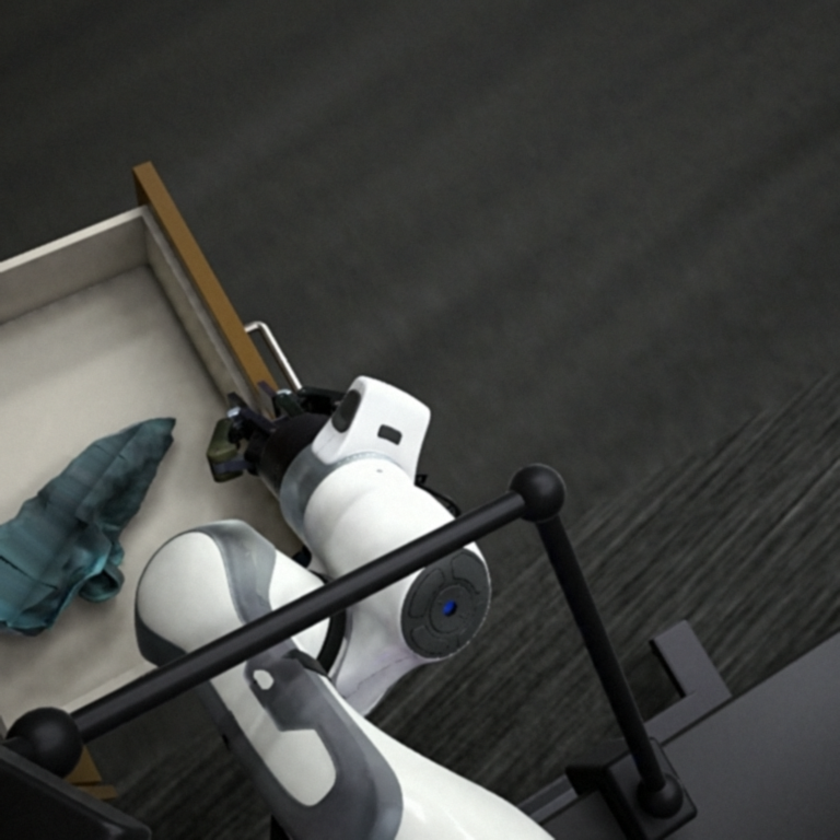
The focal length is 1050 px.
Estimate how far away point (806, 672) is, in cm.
84.3
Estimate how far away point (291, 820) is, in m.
0.51
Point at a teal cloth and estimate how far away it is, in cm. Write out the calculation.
Pixel: (101, 482)
Edge pixels: (33, 636), (103, 436)
Span in pixels = sqrt((103 - 33)^2 + (636 - 436)^2) = 212 px
Real span ≈ 19.4 cm
Distance from the camera = focal length * real span / span in pixels = 1050 * 19.4 / 212 = 96.1 cm
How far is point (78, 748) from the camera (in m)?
0.46
